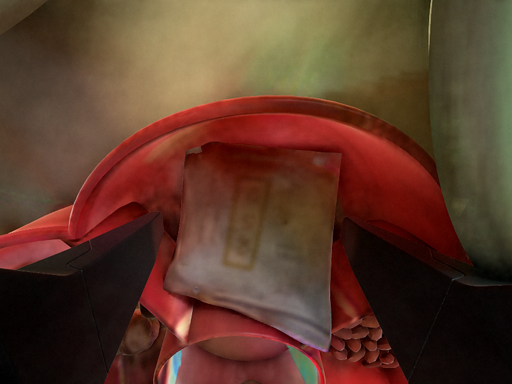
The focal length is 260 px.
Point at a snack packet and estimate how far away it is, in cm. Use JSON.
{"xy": [266, 211], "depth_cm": 11.0}
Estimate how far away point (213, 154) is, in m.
0.12
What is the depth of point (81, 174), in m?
0.14
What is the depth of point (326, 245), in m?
0.11
